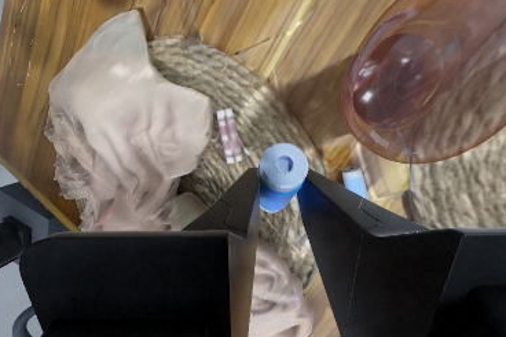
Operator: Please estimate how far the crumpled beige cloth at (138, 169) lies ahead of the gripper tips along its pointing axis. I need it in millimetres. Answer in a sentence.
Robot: The forward offset of the crumpled beige cloth at (138, 169) from the gripper's fingertips along the approach axis is 144 mm.
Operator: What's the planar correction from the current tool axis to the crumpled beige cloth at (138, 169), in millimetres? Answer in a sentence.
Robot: The sideways and vertical offset from the gripper's axis to the crumpled beige cloth at (138, 169) is 125 mm left and 70 mm down.
